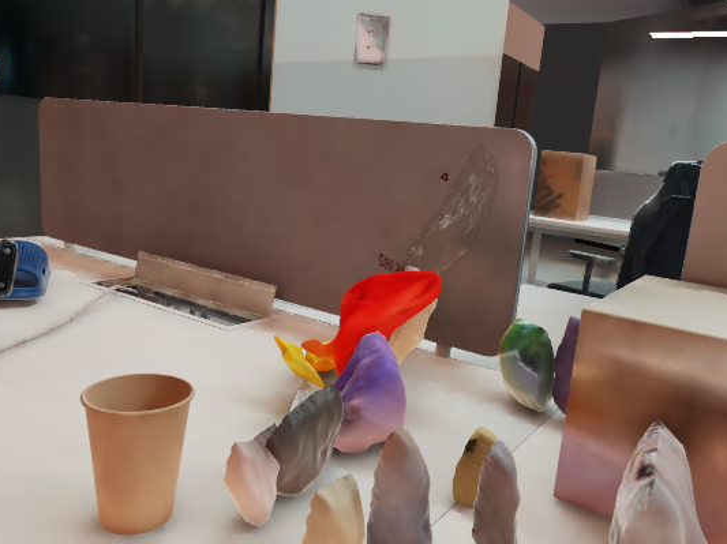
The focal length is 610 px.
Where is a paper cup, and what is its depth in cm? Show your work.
Pixel: (123, 461)
Edge pixels: (137, 373), (137, 534)
Size in pixels = 534 − 373 = 161 px
Physical size ≈ 11.8 cm
Distance = focal length × physical size / size in pixels = 610 × 11.8 / 161 = 44.7 cm
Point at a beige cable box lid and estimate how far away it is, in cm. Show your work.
Pixel: (216, 286)
Edge pixels: (197, 303), (207, 268)
Size in pixels = √((207 − 197)² + (303 − 268)²) = 36 px
Physical size ≈ 6.7 cm
Distance = focal length × physical size / size in pixels = 610 × 6.7 / 36 = 113.5 cm
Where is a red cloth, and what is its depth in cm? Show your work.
Pixel: (397, 300)
Edge pixels: (316, 355), (421, 271)
Size in pixels = √((421 − 316)² + (355 − 271)²) = 134 px
Physical size ≈ 17.2 cm
Distance = focal length × physical size / size in pixels = 610 × 17.2 / 134 = 78.3 cm
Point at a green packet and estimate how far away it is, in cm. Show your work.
Pixel: (535, 348)
Edge pixels: (527, 320), (527, 406)
Size in pixels = 406 − 320 = 86 px
Physical size ≈ 10.6 cm
Distance = focal length × physical size / size in pixels = 610 × 10.6 / 86 = 75.2 cm
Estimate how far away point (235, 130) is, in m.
1.092
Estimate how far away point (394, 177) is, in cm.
92.8
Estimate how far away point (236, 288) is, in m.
1.086
